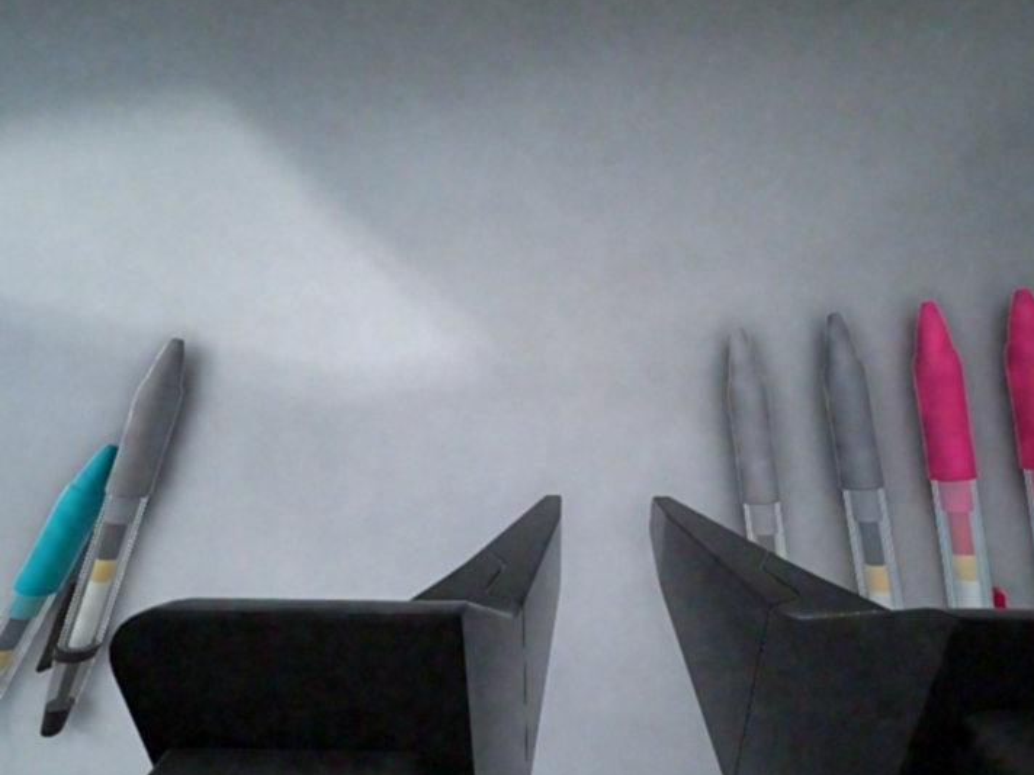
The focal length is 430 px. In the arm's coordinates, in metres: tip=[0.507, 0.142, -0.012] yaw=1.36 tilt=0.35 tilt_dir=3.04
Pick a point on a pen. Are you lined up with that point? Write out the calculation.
Pen: pixel (74, 621)
Spot straight below the gripper: (598, 495)
Offset right in the image ≈ -0.180 m
Offset up in the image ≈ -0.045 m
Image right, in the arm's axes = (cos(yaw), sin(yaw)) = (cos(1.36), sin(1.36)) = (0.209, 0.978)
Image up, in the arm's axes = (-sin(yaw), cos(yaw)) = (-0.978, 0.209)
Move = offset right * image right + offset up * image up = -0.180 * (0.209, 0.978) + (-0.045) * (-0.978, 0.209) = (0.006, -0.185) m
New position = tip + move = (0.507, 0.142) + (0.006, -0.185) = (0.513, -0.043) m
Length of the move = sqrt(0.006^2 + (-0.185)^2) = 0.185 m
Lined up (within 0.02 m)? 0.185 >= 0.02, so no
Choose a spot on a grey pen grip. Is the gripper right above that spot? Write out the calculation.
Grey pen grip: pixel (860, 441)
Spot straight below the gripper: (598, 495)
Offset right in the image ≈ 0.081 m
Offset up in the image ≈ 0.019 m
Image right, in the arm's axes = (cos(yaw), sin(yaw)) = (cos(1.36), sin(1.36)) = (0.209, 0.978)
Image up, in the arm's axes = (-sin(yaw), cos(yaw)) = (-0.978, 0.209)
Move = offset right * image right + offset up * image up = 0.081 * (0.209, 0.978) + 0.019 * (-0.978, 0.209) = (-0.002, 0.083) m
New position = tip + move = (0.507, 0.142) + (-0.002, 0.083) = (0.505, 0.225) m
Length of the move = sqrt((-0.002)^2 + 0.083^2) = 0.083 m
Lined up (within 0.02 m)? 0.083 >= 0.02, so no
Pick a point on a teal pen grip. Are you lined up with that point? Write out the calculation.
Teal pen grip: pixel (57, 560)
Spot straight below the gripper: (598, 495)
Offset right in the image ≈ -0.189 m
Offset up in the image ≈ -0.024 m
Image right, in the arm's axes = (cos(yaw), sin(yaw)) = (cos(1.36), sin(1.36)) = (0.209, 0.978)
Image up, in the arm's axes = (-sin(yaw), cos(yaw)) = (-0.978, 0.209)
Move = offset right * image right + offset up * image up = -0.189 * (0.209, 0.978) + (-0.024) * (-0.978, 0.209) = (-0.016, -0.190) m
New position = tip + move = (0.507, 0.142) + (-0.016, -0.190) = (0.491, -0.048) m
Length of the move = sqrt((-0.016)^2 + (-0.190)^2) = 0.191 m
Lined up (within 0.02 m)? 0.191 >= 0.02, so no
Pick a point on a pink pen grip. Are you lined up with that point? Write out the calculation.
Pink pen grip: pixel (1031, 418)
Spot straight below the gripper: (598, 495)
Offset right in the image ≈ 0.134 m
Offset up in the image ≈ 0.027 m
Image right, in the arm's axes = (cos(yaw), sin(yaw)) = (cos(1.36), sin(1.36)) = (0.209, 0.978)
Image up, in the arm's axes = (-sin(yaw), cos(yaw)) = (-0.978, 0.209)
Move = offset right * image right + offset up * image up = 0.134 * (0.209, 0.978) + 0.027 * (-0.978, 0.209) = (0.002, 0.137) m
New position = tip + move = (0.507, 0.142) + (0.002, 0.137) = (0.509, 0.279) m
Length of the move = sqrt(0.002^2 + 0.137^2) = 0.137 m
Lined up (within 0.02 m)? 0.137 >= 0.02, so no
